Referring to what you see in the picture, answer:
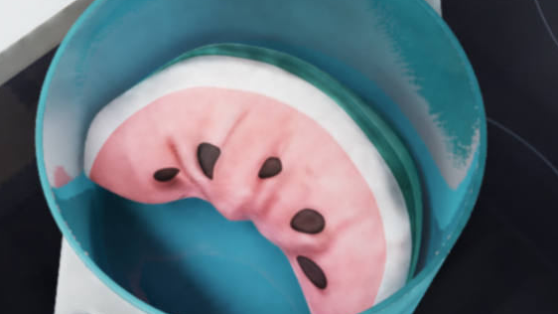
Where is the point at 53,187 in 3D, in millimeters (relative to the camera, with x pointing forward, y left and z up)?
(277, 57, -8)

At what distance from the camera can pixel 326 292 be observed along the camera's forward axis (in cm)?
31.4

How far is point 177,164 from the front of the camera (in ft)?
1.032

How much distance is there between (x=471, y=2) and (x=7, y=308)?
189 millimetres

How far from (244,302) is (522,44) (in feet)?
0.441

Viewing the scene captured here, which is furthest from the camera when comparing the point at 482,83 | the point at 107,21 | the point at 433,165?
the point at 482,83

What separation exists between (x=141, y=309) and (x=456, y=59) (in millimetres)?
106

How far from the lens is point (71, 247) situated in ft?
0.863

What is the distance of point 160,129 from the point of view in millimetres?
314

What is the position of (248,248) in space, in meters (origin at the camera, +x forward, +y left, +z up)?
(0.347, 0.010, -0.029)

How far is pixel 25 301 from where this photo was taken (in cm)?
34.0

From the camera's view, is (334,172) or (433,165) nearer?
(334,172)

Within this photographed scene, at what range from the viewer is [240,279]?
342 mm

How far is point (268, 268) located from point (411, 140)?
0.061 metres

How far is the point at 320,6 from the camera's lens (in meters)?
0.324

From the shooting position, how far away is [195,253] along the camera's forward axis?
34.6 centimetres

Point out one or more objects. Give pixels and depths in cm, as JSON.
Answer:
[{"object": "watermelon slice", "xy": [231, 157], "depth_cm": 31.3}]
